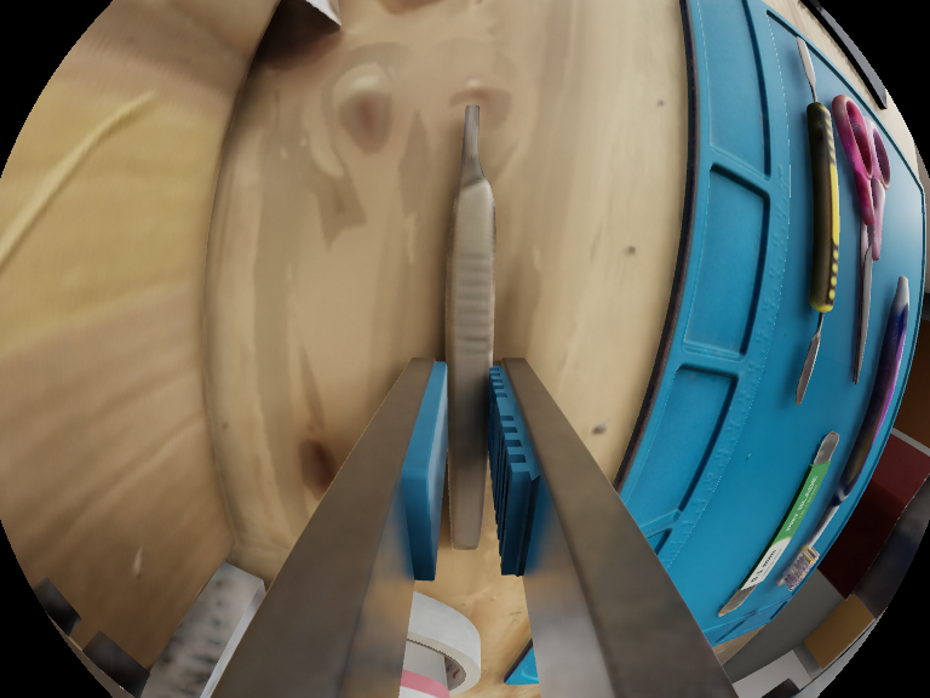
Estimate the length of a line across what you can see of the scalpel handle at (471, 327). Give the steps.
True size ≈ 1.1 cm
Edges: (445, 326), (493, 328)
Size in pixels = √((493 - 445)² + (328 - 326)²) = 48 px
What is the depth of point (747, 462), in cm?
9.1
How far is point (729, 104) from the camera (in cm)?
6.2
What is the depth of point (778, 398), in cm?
8.5
